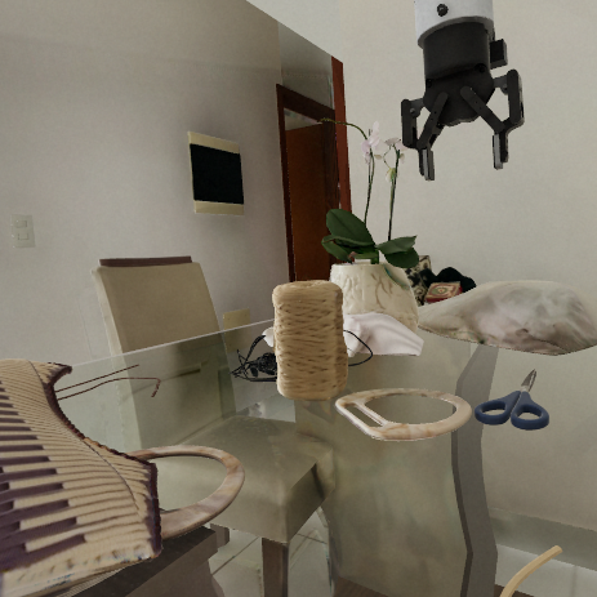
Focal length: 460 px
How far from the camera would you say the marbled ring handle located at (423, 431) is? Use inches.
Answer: 17.6
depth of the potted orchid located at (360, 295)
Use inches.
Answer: 34.7
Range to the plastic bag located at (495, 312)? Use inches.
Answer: 32.3
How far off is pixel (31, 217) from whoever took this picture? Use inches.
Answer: 69.8
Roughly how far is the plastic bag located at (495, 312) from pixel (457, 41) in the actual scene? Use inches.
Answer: 18.4
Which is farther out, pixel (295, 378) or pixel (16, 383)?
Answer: pixel (295, 378)
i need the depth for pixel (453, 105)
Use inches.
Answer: 21.8
